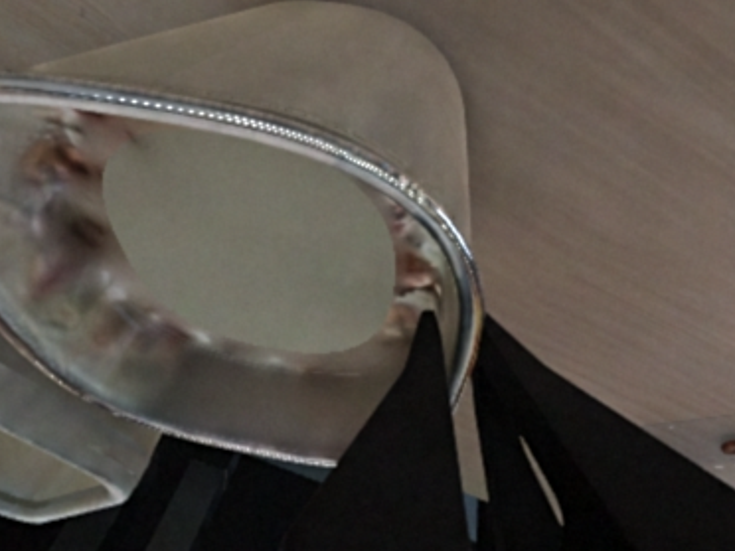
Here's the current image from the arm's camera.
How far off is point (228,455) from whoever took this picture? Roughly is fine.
62 cm

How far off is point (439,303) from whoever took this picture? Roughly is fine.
14 cm

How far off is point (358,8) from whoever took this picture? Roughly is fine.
18 cm

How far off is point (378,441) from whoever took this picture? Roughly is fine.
6 cm

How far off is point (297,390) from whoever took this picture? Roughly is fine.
19 cm

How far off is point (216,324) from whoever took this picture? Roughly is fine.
19 cm

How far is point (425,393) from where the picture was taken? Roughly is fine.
7 cm

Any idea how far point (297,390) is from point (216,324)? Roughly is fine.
4 cm

